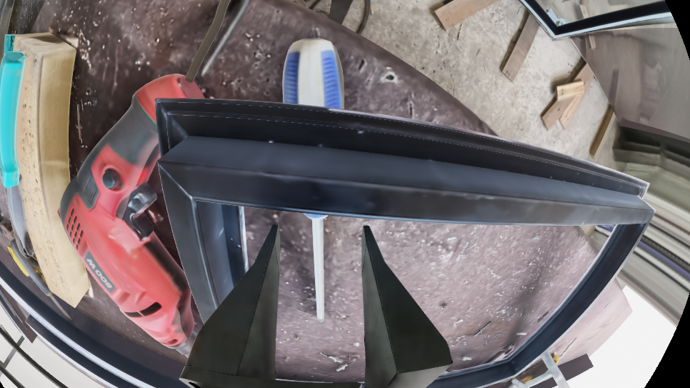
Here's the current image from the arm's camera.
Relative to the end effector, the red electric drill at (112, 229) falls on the left.
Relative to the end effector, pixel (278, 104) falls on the left.
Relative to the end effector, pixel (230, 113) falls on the left.
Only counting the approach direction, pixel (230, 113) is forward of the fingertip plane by 2.0 centimeters.
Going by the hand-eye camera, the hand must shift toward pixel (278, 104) up.
